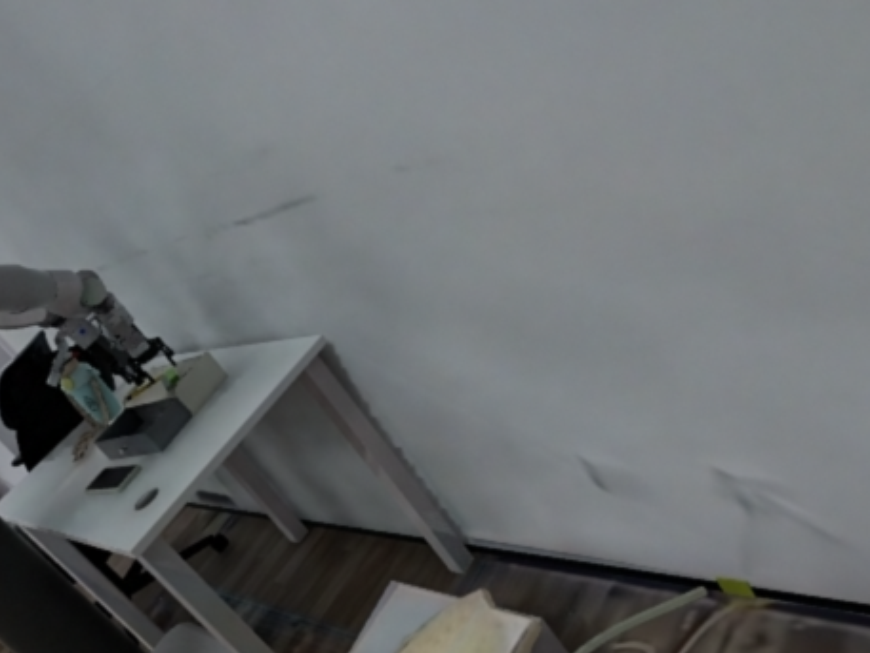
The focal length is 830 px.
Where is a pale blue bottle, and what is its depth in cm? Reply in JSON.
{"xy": [98, 396], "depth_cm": 215.8}
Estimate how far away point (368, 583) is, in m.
2.306
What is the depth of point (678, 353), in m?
1.283
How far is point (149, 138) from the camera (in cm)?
169.5
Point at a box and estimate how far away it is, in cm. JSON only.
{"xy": [172, 412], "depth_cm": 183.8}
